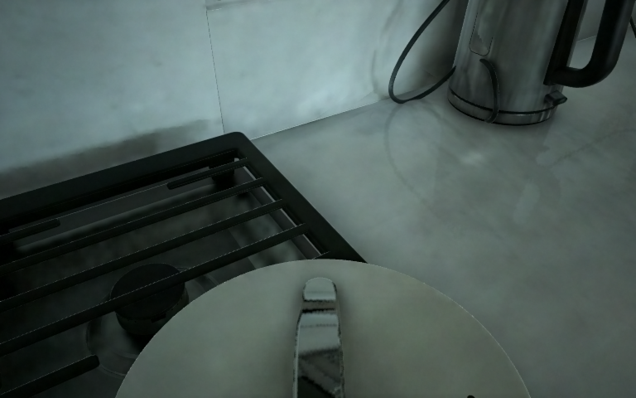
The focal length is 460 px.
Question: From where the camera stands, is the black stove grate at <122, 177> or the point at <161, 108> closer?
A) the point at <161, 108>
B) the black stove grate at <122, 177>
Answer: B

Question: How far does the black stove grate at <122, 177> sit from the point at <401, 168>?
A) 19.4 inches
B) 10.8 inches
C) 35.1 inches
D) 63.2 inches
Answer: B

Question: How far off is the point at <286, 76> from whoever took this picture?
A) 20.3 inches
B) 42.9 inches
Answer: A

